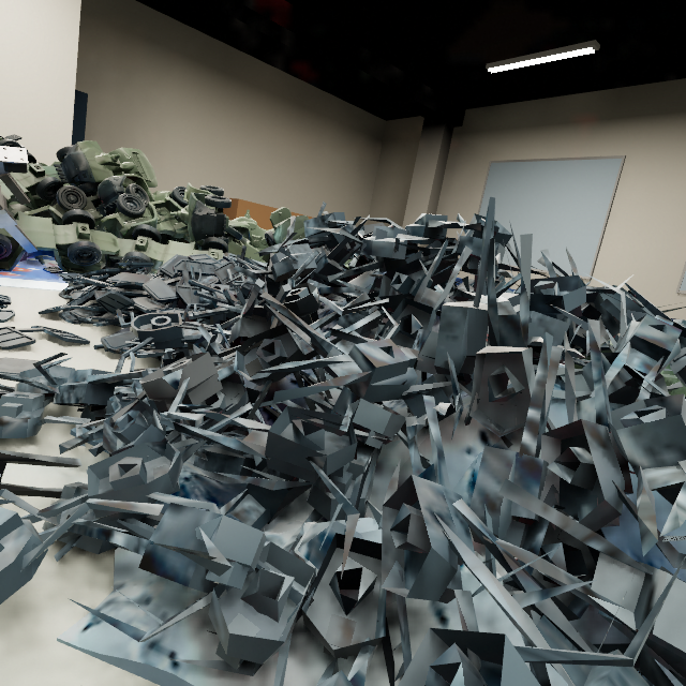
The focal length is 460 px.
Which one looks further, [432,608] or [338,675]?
[432,608]

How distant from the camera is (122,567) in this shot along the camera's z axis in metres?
0.142

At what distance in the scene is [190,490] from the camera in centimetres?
19.0

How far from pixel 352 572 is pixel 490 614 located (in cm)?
3.5

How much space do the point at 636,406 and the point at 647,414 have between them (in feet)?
0.043

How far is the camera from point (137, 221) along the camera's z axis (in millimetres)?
784

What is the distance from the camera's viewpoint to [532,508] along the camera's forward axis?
0.332ft

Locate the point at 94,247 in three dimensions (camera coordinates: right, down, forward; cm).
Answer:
(-37.0, -14.3, 68.5)

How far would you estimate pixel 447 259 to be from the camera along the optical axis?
0.768ft

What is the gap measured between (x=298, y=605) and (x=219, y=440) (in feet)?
0.192

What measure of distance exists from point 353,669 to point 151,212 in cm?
85.0

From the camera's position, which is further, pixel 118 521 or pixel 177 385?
pixel 177 385

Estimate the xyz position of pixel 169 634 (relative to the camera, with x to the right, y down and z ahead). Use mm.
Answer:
(-44, 74, 117)

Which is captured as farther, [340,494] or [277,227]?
[277,227]

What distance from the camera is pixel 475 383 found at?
0.152 metres

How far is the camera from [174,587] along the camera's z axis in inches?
4.99

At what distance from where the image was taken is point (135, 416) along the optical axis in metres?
0.168
